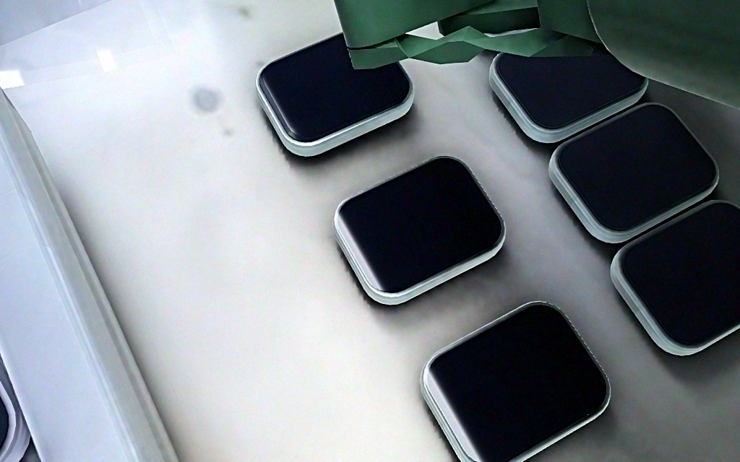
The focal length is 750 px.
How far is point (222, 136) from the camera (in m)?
0.255
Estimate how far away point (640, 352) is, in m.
0.227
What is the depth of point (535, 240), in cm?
24.1
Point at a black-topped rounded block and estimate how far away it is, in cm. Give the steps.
Position in the image: (616, 162)
Edge pixels: (569, 205), (695, 136)
Size in pixels = √((695 - 569)² + (205 - 136)²) = 144 px
True size ≈ 4.8 cm
Depth = focal length × true size / size in pixels = 750 × 4.8 / 144 = 25.0 cm
